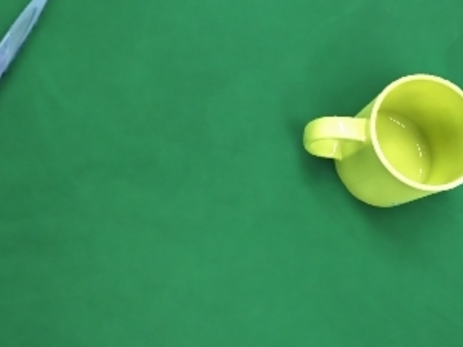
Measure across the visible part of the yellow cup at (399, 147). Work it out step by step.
Physical span ≈ 7.7 cm
Endpoints: (376, 98), (423, 196)
Span in the image = sqrt((423 - 376)^2 + (196 - 98)^2) = 109 px
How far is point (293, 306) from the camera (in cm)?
48.1
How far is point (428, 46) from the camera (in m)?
0.558
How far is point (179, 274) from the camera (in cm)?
47.6
